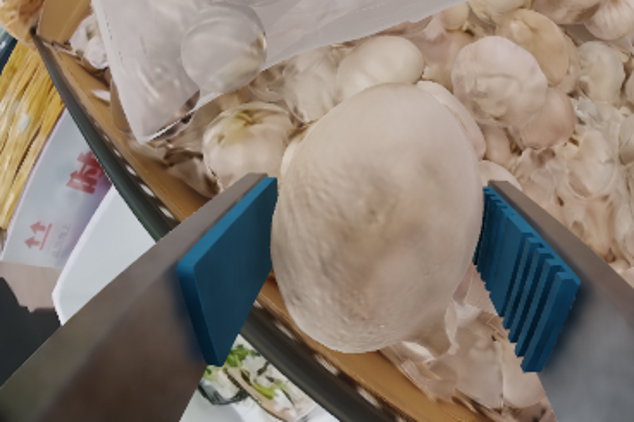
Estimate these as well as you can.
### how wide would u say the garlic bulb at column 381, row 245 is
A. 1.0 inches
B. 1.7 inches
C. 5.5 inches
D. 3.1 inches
B. 1.7 inches

